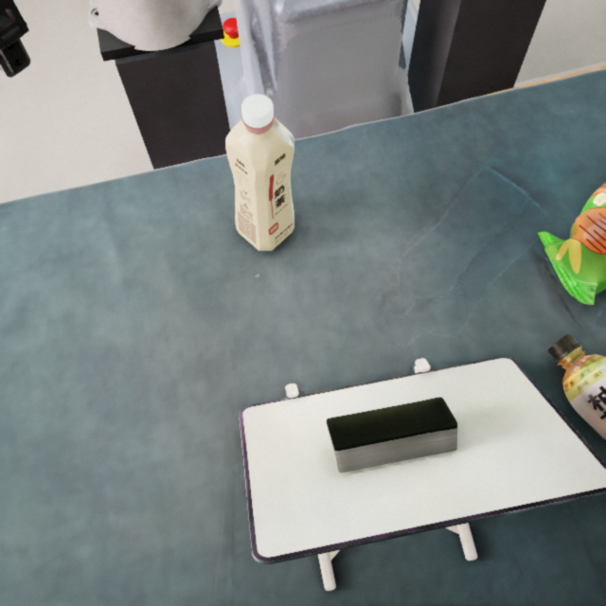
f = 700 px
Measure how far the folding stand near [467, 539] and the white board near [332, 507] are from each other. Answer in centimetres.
19 cm
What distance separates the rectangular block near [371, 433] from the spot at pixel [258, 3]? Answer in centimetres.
75 cm
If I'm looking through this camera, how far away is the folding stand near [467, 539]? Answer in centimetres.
70 cm
